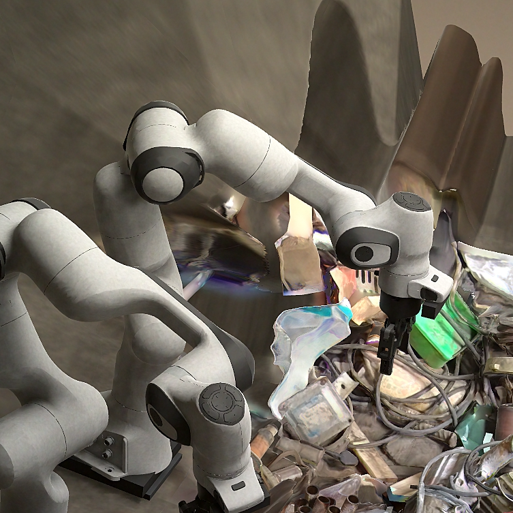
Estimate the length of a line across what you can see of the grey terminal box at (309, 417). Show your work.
Physical size ~ 10.9 cm
Opposite edges: (293, 429), (340, 397)
Size in the image = sqrt((340 - 293)**2 + (429 - 397)**2) = 57 px
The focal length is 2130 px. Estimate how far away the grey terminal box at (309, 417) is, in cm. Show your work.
Distance = focal length * physical size / size in the image = 2130 * 10.9 / 57 = 407.3 cm
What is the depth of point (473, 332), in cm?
420.8
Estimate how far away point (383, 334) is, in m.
3.786
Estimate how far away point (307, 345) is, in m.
4.030
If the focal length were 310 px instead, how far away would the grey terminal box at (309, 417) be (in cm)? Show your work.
Distance = focal length * physical size / size in the image = 310 * 10.9 / 57 = 59.3 cm
